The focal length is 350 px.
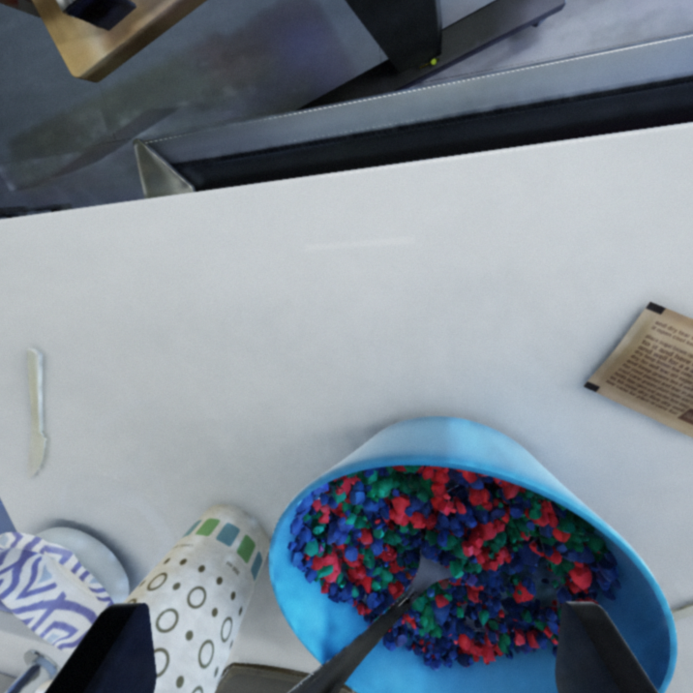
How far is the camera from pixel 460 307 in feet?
0.583

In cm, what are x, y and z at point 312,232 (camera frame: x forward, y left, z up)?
(18.2, 1.7, 6.4)

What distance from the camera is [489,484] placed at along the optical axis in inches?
7.29

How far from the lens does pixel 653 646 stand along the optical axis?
16.1 centimetres

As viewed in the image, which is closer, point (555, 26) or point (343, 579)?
point (343, 579)

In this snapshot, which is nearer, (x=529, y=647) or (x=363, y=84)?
(x=529, y=647)

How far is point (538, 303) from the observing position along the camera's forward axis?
16.6cm

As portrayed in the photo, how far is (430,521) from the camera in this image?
0.188 meters

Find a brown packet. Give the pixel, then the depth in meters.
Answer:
[679,369], 0.155 meters

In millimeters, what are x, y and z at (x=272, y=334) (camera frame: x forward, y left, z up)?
(219, 44, 12)

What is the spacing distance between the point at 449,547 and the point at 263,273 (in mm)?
172

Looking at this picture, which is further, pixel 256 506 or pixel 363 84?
pixel 363 84

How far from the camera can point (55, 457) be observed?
342 mm

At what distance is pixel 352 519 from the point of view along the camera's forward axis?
0.208 meters

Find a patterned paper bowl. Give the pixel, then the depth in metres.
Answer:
[69,567], 0.334 metres

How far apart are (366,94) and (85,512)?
87.1cm

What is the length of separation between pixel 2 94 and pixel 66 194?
1.239 ft

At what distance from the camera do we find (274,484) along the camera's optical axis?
277 millimetres

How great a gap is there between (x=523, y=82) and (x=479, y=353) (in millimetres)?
148
